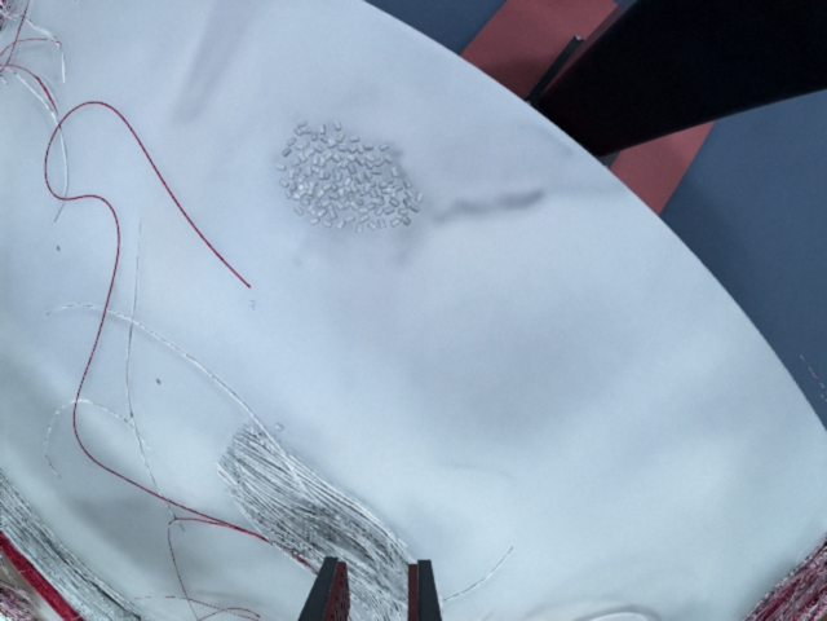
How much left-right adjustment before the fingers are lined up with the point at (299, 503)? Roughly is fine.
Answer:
Probably 5 cm left.
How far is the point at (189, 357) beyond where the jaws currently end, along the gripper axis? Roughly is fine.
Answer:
The point at (189, 357): 7 cm.
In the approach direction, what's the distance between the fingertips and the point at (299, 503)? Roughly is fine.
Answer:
Around 7 cm forward.
